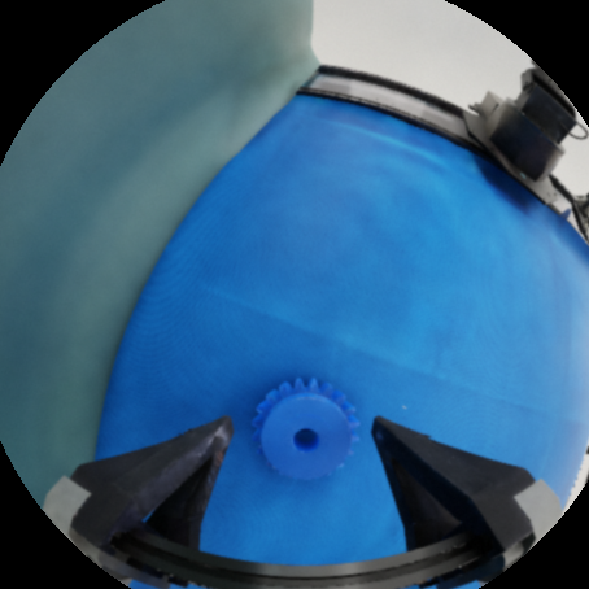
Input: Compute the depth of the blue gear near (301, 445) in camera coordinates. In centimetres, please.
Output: 11.2 cm
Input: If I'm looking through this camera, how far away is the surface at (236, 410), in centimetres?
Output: 15.2 cm
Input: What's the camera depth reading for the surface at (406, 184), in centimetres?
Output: 21.2 cm
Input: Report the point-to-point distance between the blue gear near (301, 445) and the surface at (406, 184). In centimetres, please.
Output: 25.9 cm
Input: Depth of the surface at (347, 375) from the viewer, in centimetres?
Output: 15.7 cm
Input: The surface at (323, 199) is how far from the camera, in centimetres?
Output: 20.6 cm
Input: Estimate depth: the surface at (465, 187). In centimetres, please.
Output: 21.4 cm
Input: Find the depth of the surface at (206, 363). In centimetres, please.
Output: 16.3 cm
